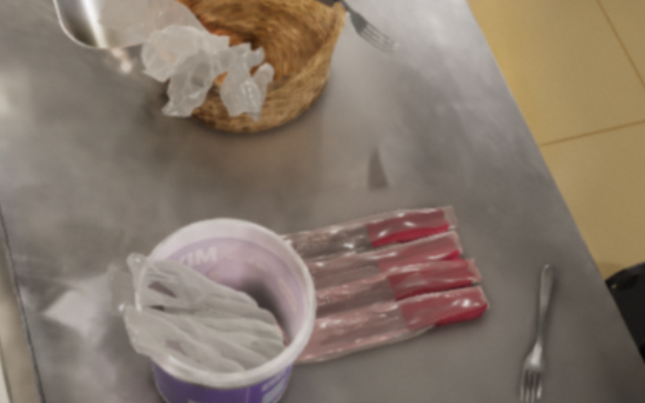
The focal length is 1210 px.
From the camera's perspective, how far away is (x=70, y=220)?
1.430 meters

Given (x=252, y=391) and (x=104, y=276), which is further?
(x=104, y=276)

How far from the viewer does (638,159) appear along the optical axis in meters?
2.628

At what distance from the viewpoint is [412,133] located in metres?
1.537

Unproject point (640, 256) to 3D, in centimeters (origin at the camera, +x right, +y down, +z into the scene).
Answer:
(65.3, 11.2, 250.3)

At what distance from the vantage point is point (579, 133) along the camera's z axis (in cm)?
265.1

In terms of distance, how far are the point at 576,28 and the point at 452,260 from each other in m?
1.513

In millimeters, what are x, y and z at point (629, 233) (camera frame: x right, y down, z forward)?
(637, 67, 2529)

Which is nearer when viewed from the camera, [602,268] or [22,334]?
[22,334]

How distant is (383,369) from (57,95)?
0.539 meters

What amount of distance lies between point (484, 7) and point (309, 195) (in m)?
1.460

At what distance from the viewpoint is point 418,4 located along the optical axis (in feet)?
5.404

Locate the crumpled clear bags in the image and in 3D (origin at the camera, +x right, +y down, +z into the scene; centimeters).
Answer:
[177,40], at (-16.6, -18.4, 137.9)

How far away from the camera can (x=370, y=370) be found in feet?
4.476

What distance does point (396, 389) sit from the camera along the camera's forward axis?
135.5cm

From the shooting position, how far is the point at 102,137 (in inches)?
58.81

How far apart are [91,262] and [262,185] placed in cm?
22.9

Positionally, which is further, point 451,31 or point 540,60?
point 540,60

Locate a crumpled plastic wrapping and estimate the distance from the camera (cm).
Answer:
[236,329], 129.8 cm

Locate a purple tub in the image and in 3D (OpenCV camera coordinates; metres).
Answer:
(265, 253), at (-0.061, 0.055, 1.285)
